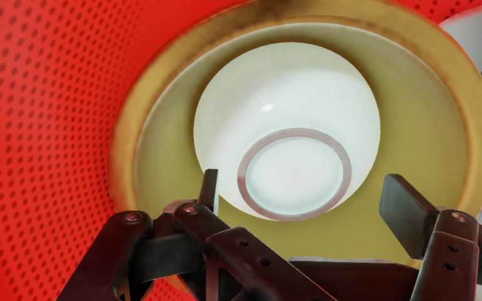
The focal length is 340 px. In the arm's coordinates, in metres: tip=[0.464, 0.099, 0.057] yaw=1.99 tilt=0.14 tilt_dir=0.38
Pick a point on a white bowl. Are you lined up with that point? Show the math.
White bowl: pixel (295, 163)
Where the gripper would land: (291, 158)
Offset right in the picture ≈ 0.002 m
Offset up in the picture ≈ -0.004 m
Picture right, in the arm's axes = (cos(yaw), sin(yaw)) = (cos(1.99), sin(1.99)) = (-0.407, 0.913)
Picture up, in the arm's axes = (-sin(yaw), cos(yaw)) = (-0.913, -0.407)
Move = offset right · picture right + offset up · picture up = 0.002 · (-0.407, 0.913) + (-0.004) · (-0.913, -0.407) = (0.003, 0.003) m
Goal = tip + move = (0.464, 0.099) + (0.003, 0.003) = (0.467, 0.102) m
Length of the move = √(0.003² + 0.003²) = 0.004 m
Lined up (within 0.02 m)? 0.004 < 0.02, so yes
